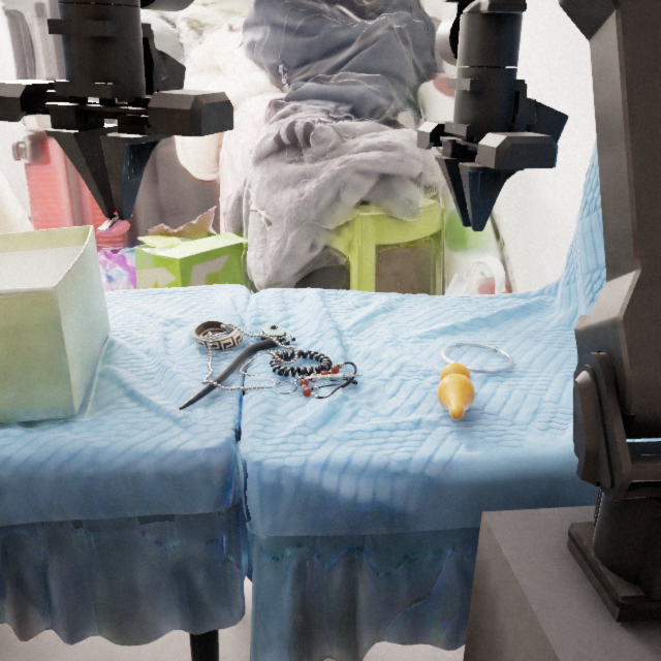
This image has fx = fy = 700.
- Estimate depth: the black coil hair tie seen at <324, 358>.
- ~651 mm
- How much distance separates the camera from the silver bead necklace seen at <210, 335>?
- ~658 mm
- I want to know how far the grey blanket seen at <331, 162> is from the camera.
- ~1099 mm
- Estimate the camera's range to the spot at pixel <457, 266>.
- ~1203 mm
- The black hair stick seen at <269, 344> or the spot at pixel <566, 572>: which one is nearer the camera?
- the spot at pixel <566, 572>
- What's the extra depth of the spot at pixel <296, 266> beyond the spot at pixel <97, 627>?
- ~564 mm
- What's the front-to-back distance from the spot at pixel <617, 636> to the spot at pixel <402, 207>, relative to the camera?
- ~750 mm
